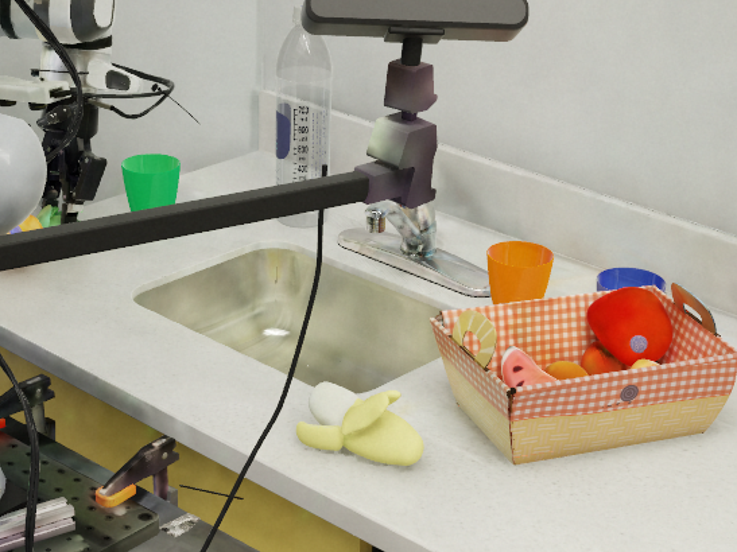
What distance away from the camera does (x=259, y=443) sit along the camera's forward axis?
1379 millimetres

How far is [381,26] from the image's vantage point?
1262 mm

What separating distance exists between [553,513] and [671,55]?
0.64 m

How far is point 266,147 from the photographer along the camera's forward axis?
7.914ft

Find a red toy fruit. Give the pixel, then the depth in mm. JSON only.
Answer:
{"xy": [637, 314], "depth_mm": 1696}

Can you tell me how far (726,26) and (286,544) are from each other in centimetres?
76.5

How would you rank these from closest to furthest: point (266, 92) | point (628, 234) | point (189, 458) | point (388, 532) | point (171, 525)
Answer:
point (388, 532)
point (171, 525)
point (189, 458)
point (628, 234)
point (266, 92)

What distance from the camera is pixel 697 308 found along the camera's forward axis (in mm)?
1679

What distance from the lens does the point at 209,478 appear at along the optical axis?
1.70 meters

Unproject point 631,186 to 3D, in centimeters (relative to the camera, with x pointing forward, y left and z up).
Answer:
(200.4, -31.9, 10.9)

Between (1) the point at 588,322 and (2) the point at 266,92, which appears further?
(2) the point at 266,92

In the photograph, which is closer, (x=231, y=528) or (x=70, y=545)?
(x=70, y=545)

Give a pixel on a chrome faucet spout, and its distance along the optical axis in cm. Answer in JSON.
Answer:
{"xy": [404, 225], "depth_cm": 192.5}

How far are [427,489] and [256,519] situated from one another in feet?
0.67

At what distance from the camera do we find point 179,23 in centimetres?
235.6

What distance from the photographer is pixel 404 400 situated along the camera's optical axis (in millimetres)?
1721

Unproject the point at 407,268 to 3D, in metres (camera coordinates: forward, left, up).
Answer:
(2.023, -0.048, 0.009)

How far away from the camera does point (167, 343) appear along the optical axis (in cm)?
182.5

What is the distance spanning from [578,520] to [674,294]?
12.43 inches
